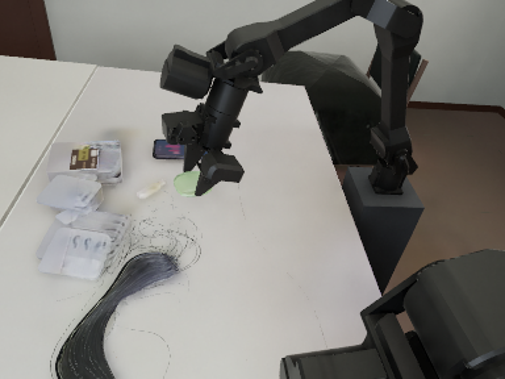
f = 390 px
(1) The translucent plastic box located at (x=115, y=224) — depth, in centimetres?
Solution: roughly 64.3 centimetres
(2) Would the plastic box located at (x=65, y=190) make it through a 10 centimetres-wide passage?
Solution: yes
